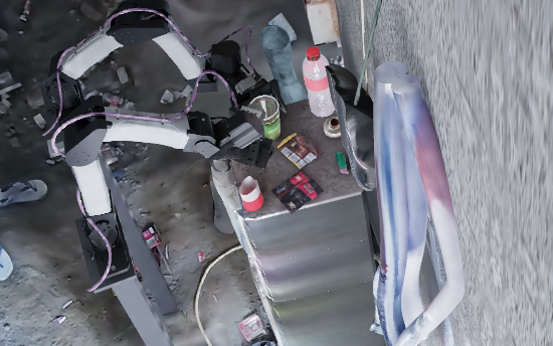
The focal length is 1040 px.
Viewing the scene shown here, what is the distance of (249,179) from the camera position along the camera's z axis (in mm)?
2432

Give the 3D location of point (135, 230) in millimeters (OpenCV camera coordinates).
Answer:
(-432, 177, 3184)

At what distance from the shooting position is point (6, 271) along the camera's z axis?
3754mm

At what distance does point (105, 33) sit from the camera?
2465 mm

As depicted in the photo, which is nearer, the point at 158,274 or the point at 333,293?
the point at 333,293

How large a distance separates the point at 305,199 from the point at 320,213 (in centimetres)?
7.1

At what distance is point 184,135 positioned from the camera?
2.14m

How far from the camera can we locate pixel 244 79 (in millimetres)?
2478

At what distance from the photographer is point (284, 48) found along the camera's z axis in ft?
12.55

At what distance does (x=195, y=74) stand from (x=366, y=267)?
695mm

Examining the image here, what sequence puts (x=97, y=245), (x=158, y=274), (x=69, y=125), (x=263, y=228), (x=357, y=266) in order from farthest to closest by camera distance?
1. (x=158, y=274)
2. (x=357, y=266)
3. (x=263, y=228)
4. (x=97, y=245)
5. (x=69, y=125)

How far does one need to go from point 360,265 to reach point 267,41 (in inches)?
56.23

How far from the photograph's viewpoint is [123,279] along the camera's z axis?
2.39m

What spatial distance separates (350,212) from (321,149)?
0.558 ft

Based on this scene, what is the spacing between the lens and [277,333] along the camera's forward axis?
3.08 m

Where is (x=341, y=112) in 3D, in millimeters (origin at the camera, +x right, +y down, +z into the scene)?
(137, -129, 2197)

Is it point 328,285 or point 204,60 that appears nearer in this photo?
point 204,60

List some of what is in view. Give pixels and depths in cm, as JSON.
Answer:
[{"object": "grey flip flop", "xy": [6, 194], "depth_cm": 401.9}]
